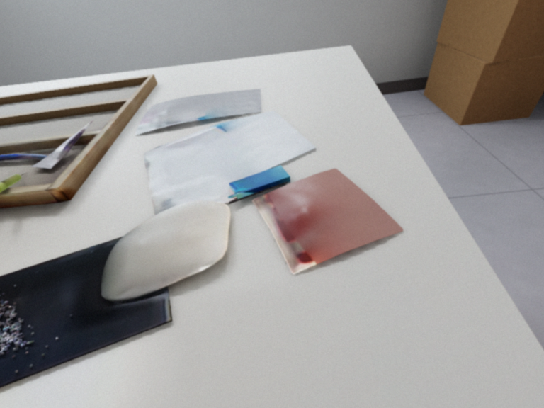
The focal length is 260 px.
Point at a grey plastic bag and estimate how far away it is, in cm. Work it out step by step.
Location: (226, 105)
Edge pixels: (140, 120), (260, 97)
Size in pixels = √((260 - 140)² + (120 - 97)²) = 122 px
Physical size ≈ 21.6 cm
Depth = focal length · physical size / size in pixels = 260 · 21.6 / 122 = 46.0 cm
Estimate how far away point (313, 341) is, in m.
0.171
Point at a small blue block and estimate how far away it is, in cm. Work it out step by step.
Location: (273, 174)
Edge pixels: (233, 192), (286, 172)
Size in pixels = √((286 - 233)² + (192 - 172)²) = 57 px
Physical size ≈ 6.5 cm
Depth = focal length · physical size / size in pixels = 260 · 6.5 / 57 = 29.6 cm
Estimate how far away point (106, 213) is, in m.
0.293
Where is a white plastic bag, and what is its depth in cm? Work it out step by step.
Location: (181, 162)
Edge pixels: (150, 190), (300, 133)
Size in pixels = √((300 - 150)² + (190 - 133)²) = 160 px
Physical size ≈ 21.0 cm
Depth = focal length · physical size / size in pixels = 260 · 21.0 / 160 = 34.1 cm
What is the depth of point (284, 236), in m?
0.233
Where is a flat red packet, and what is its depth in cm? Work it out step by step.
Location: (332, 217)
Edge pixels: (273, 236), (370, 197)
Size in pixels = √((370 - 273)² + (236 - 197)²) = 105 px
Physical size ≈ 10.3 cm
Depth = focal length · physical size / size in pixels = 260 · 10.3 / 105 = 25.5 cm
